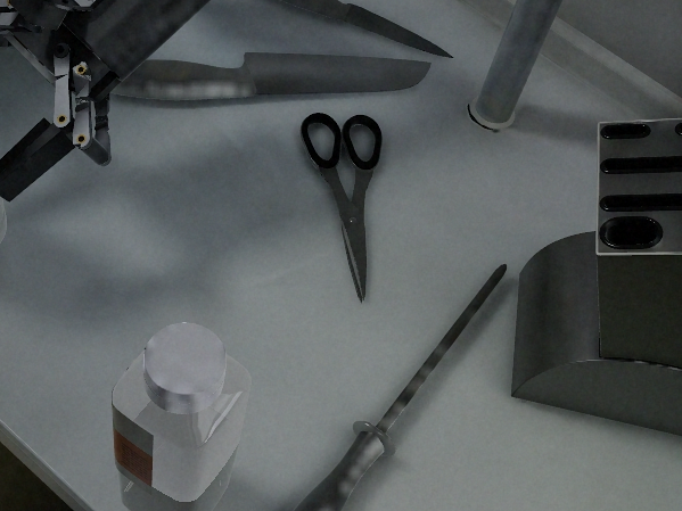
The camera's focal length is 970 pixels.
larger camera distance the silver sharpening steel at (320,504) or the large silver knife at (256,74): large silver knife
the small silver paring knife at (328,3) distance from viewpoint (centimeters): 88.7
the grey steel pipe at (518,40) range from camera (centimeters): 77.7
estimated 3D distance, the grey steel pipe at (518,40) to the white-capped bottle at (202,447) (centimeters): 44.9
